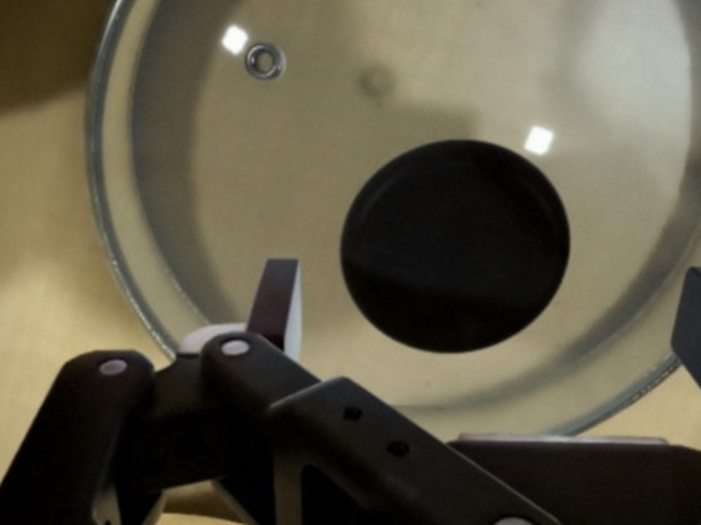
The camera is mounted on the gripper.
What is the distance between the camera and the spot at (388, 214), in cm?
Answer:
The spot at (388, 214) sits about 15.9 cm away.
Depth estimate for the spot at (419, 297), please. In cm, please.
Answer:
I'd say 16.9 cm.
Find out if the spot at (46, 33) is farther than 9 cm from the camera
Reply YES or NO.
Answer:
YES
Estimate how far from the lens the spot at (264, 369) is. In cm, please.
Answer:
Roughly 10.8 cm.
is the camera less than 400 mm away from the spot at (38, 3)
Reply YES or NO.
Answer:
YES
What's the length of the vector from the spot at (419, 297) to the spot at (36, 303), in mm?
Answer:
About 160 mm.
